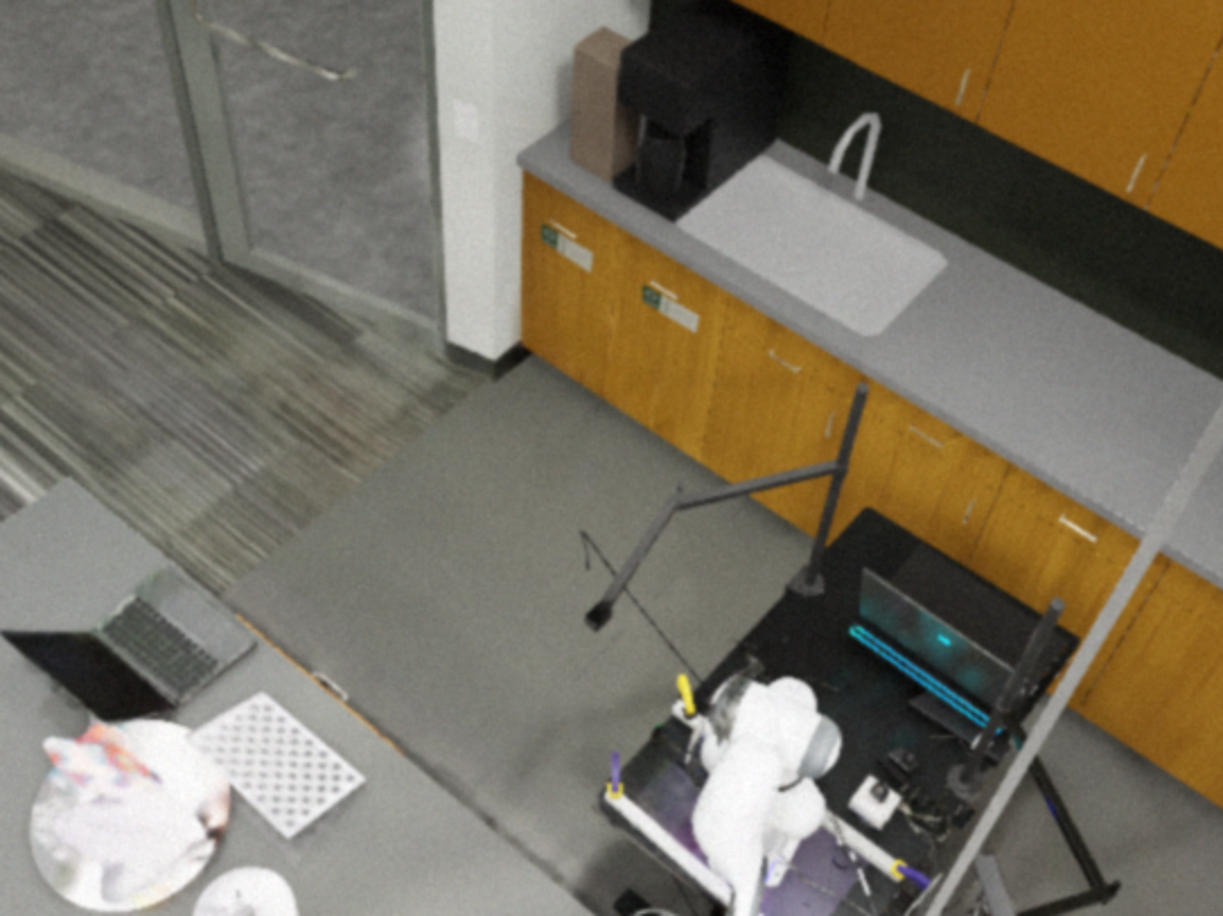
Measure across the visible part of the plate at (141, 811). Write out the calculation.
Physical span ≈ 36.8 cm
Edge pixels: (36, 800), (223, 831)
Apparent span = √((223 − 36)² + (831 − 800)²) = 190 px
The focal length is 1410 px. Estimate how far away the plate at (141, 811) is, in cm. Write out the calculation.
Distance from the camera = focal length × physical span / apparent span = 1410 × 36.8 / 190 = 273.1 cm
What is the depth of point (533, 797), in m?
3.792
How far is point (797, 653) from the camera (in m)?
3.187
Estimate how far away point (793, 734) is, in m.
2.237
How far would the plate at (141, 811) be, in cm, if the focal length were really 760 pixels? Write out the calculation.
Distance from the camera = focal length × physical span / apparent span = 760 × 36.8 / 190 = 147.2 cm
